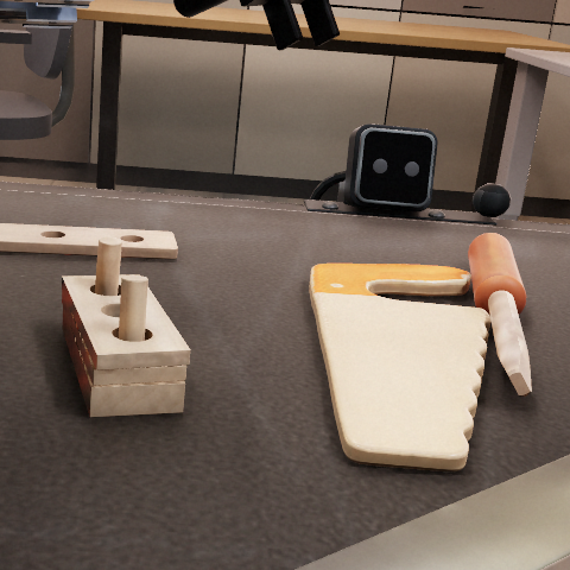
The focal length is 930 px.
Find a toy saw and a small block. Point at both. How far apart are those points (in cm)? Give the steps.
Toy saw: at (384, 417), depth ~ 27.7 cm
Small block: at (124, 405), depth ~ 27.8 cm
Difference across the image ~ 7.8 cm
Depth difference = 27.8 - 27.7 = 0.1 cm
Distance = sqrt(difference across the image**2 + depth difference**2) = sqrt(7.8**2 + 0.1**2) = 7.8 cm
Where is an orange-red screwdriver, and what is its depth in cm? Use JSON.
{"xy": [494, 274], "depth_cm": 37.7}
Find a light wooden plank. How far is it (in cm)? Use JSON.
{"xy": [35, 242], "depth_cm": 41.7}
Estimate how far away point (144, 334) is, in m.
0.285
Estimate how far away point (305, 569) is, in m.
0.093
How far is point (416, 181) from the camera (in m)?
0.522
